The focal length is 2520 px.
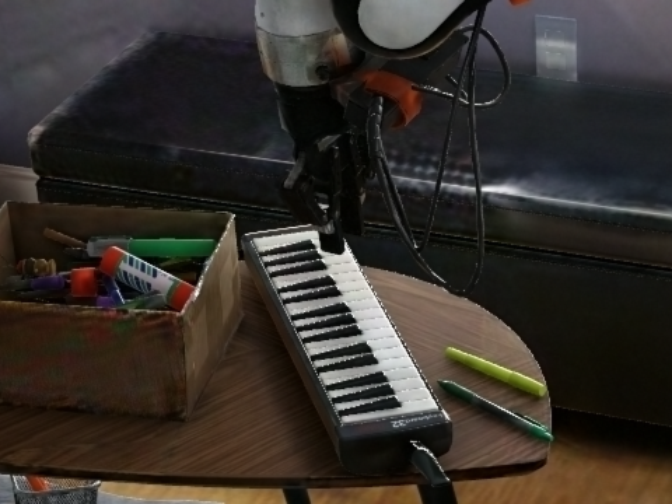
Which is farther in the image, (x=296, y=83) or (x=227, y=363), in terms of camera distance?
(x=227, y=363)

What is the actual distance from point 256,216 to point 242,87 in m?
0.275

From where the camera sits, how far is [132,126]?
401.2 cm

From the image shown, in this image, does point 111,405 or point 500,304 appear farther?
point 500,304

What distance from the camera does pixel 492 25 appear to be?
4.140 meters

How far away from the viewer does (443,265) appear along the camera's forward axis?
3829mm

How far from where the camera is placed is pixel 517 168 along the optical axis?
378.9 centimetres

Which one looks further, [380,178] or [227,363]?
[227,363]

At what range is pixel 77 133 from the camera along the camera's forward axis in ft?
13.156

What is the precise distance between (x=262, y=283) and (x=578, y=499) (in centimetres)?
149.2

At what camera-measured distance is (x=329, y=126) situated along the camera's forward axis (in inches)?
84.03

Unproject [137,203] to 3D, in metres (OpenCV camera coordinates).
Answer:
(-0.315, -0.077, 4.013)

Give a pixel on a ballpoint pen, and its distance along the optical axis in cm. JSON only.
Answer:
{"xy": [451, 387], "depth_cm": 225.9}

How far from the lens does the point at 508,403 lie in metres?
2.248

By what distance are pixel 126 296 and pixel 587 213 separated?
144.9 cm

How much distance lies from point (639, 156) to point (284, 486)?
68.55 inches

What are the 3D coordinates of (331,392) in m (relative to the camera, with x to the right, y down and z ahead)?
(-0.004, 0.123, 2.199)

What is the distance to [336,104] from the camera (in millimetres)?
2126
